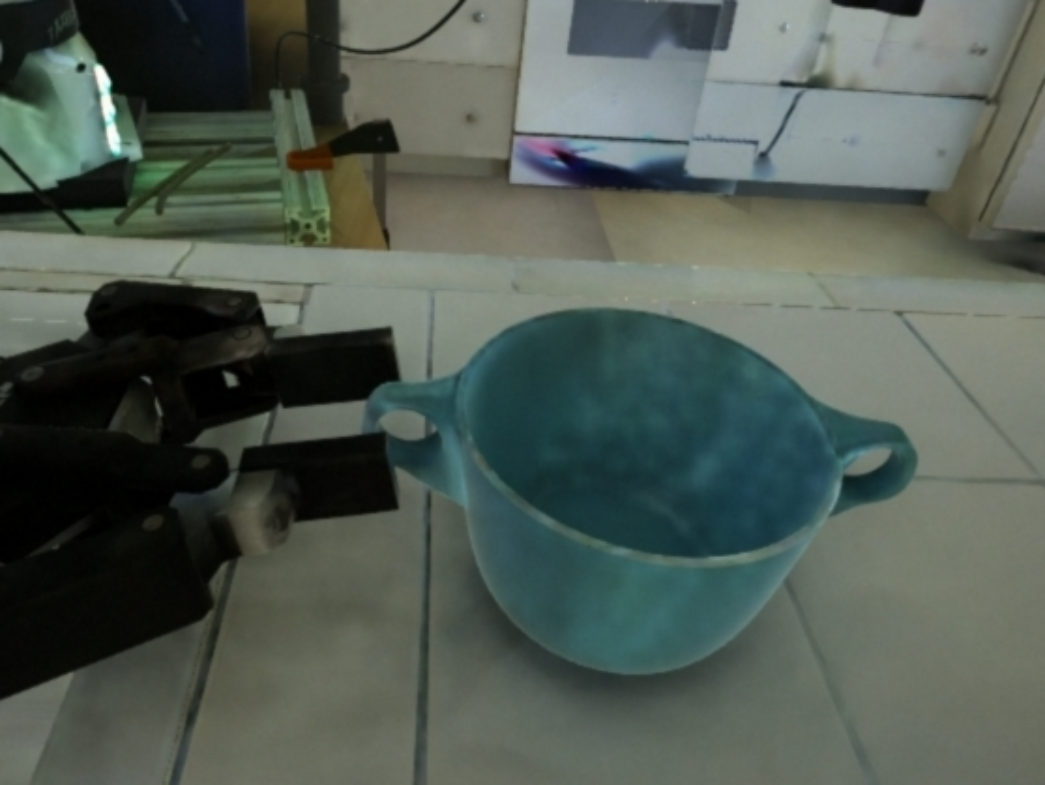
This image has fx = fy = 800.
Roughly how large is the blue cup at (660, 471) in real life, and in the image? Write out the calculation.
Physical size: about 10.0 cm
Opposite edges: (529, 318), (769, 597)
Size in pixels = sqrt((769 - 529)^2 + (597 - 318)^2) = 368 px
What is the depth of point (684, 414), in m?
0.255
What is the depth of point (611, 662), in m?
0.199
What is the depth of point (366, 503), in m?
0.202
